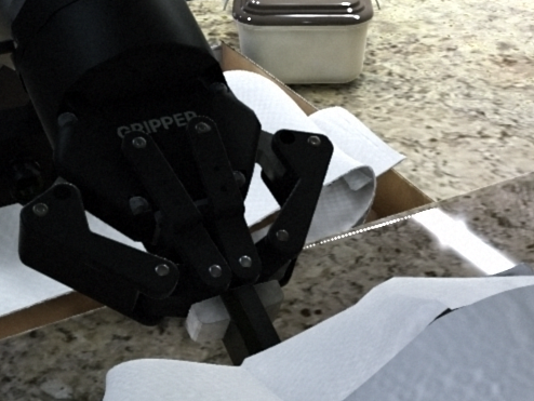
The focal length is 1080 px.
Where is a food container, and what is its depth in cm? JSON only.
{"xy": [312, 38], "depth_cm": 93.8}
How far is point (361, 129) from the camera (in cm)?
76.7
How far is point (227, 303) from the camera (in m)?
0.381
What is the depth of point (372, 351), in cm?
29.8
